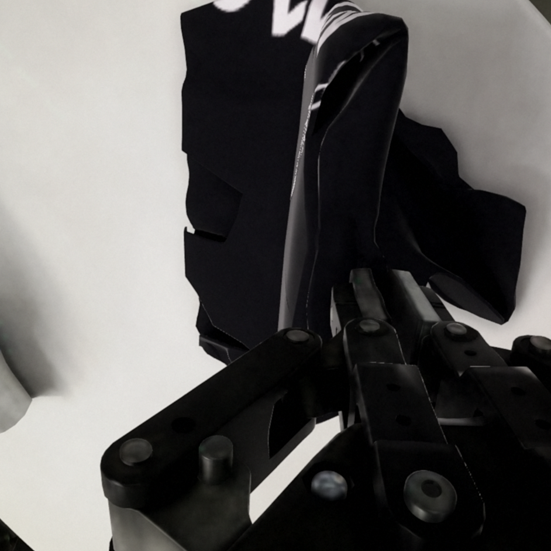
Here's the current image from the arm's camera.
pixel (130, 171) vs pixel (166, 354) farther	Pixel (166, 354)
range pixel (355, 35) to pixel (449, 302)	193 millimetres
depth to pixel (355, 35)	143 millimetres
